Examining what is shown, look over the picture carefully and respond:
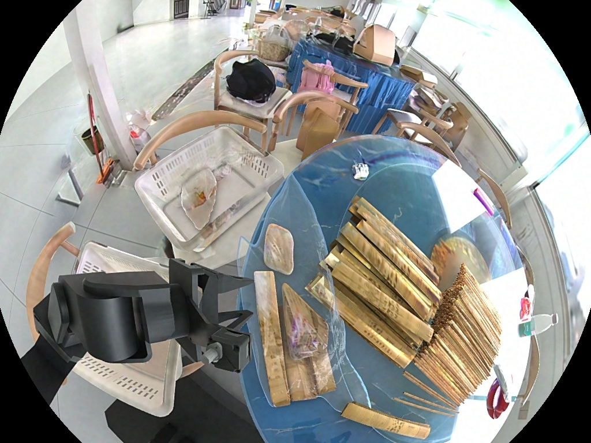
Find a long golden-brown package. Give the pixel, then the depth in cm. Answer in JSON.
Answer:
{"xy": [275, 396], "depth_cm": 28.4}

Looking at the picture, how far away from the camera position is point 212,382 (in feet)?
2.454

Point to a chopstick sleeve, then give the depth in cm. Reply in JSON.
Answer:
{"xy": [371, 291], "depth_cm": 35.7}

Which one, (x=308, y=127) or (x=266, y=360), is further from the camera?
(x=308, y=127)

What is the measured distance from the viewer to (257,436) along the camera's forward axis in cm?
54.9

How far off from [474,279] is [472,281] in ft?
0.063

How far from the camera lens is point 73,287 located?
0.101m

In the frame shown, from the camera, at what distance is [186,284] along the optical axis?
0.175 meters

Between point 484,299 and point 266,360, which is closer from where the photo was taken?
point 266,360

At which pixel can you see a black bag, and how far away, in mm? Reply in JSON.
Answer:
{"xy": [261, 85], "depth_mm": 1069}

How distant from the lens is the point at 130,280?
13.9 centimetres

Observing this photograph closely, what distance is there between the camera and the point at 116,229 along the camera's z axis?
3.445 ft

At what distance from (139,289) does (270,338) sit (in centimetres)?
26.7

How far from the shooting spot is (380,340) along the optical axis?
34.7cm

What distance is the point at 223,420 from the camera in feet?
1.832

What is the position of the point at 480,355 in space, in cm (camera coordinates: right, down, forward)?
(46.8, 33.8, 31.2)

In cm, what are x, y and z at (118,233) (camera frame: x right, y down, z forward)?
(-115.8, 7.7, 104.4)

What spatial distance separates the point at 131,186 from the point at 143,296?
1562 mm

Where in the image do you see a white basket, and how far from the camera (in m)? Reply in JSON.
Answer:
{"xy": [246, 161], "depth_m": 0.830}

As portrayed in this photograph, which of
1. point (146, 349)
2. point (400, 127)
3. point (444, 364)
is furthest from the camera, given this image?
point (400, 127)

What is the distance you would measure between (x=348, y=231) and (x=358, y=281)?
10.1 centimetres
